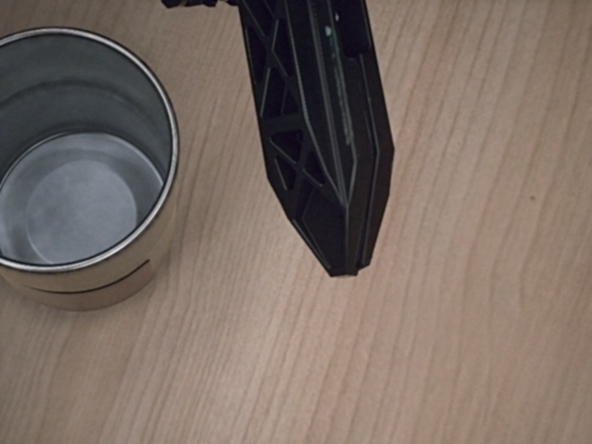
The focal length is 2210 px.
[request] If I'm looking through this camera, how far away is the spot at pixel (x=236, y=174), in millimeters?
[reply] 751
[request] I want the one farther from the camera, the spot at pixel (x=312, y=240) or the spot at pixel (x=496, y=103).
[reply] spot at pixel (x=496, y=103)
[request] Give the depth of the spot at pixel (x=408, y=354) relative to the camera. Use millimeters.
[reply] 734
